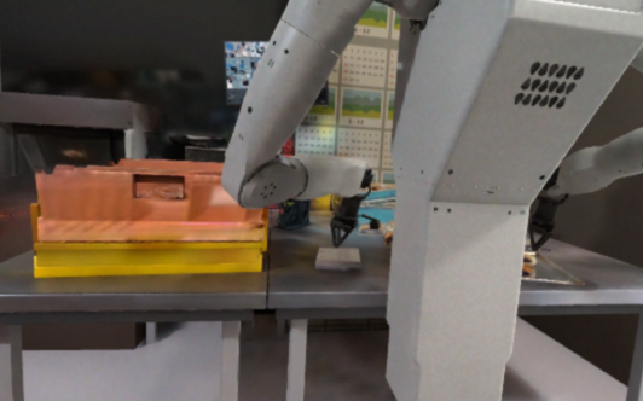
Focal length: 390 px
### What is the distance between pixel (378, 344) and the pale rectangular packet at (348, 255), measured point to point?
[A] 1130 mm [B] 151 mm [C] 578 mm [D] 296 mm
[A] 1130 mm

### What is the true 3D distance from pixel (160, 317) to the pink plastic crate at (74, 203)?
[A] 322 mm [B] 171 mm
[A] 322 mm

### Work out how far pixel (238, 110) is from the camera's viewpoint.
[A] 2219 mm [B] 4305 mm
[A] 2219 mm

